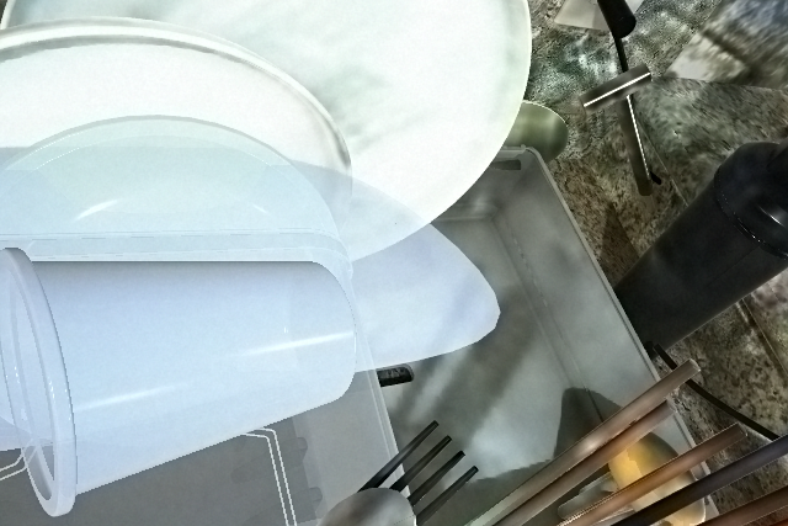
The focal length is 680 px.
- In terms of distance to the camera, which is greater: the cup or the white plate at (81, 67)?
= white plate
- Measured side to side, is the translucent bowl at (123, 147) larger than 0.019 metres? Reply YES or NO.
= YES.
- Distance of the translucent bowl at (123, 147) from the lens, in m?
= 0.273
